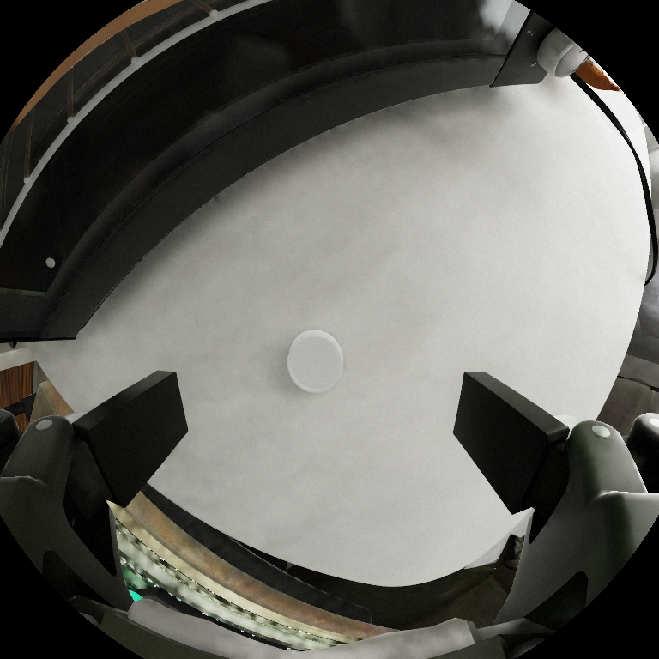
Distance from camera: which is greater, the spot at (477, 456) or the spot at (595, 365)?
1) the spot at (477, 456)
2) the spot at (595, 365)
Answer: 2
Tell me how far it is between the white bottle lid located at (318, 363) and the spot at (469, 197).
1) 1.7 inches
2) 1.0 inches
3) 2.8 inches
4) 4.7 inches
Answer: 4
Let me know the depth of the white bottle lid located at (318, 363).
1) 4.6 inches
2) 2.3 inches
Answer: 1
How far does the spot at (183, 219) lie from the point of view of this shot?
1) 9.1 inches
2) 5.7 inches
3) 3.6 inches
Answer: 3
